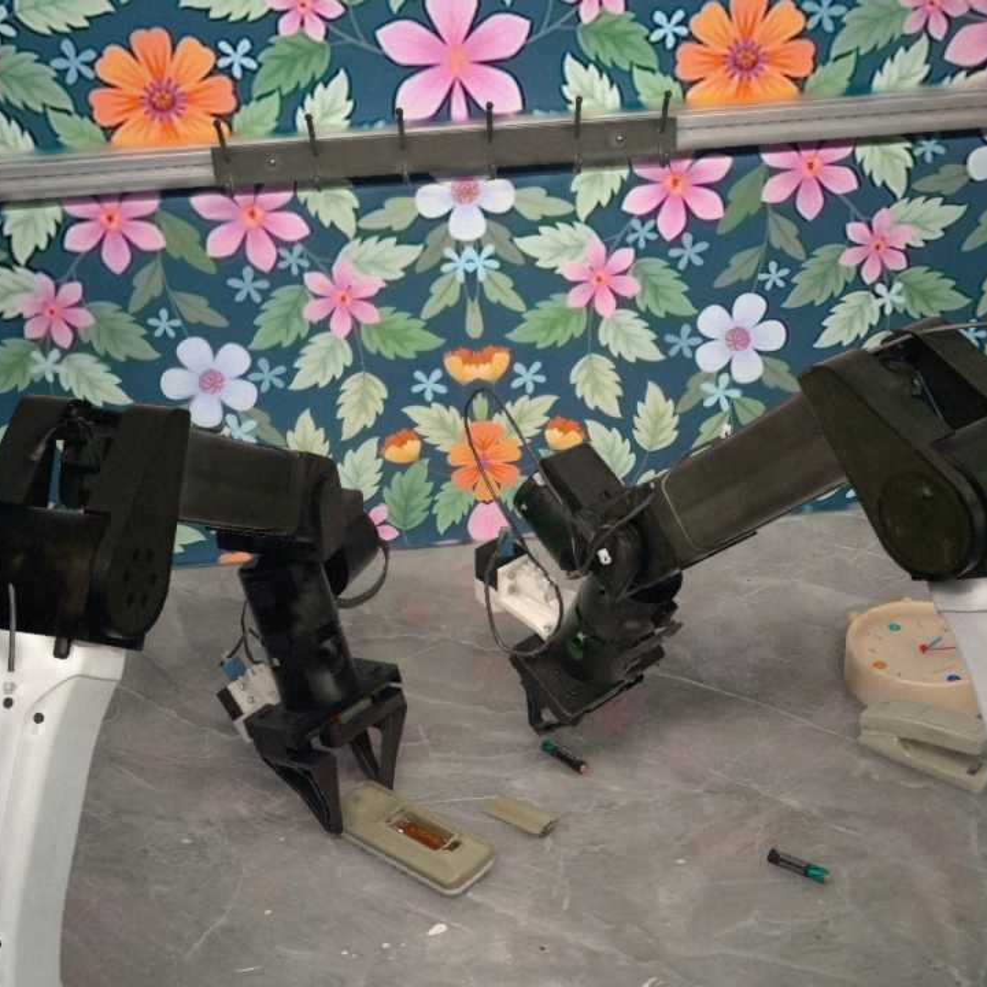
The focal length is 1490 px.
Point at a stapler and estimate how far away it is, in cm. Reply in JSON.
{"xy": [912, 735], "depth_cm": 111.7}
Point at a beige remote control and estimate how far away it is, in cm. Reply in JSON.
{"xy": [462, 850], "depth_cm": 103.8}
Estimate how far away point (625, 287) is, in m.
1.40
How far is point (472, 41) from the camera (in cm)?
127.7
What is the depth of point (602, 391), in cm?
144.3
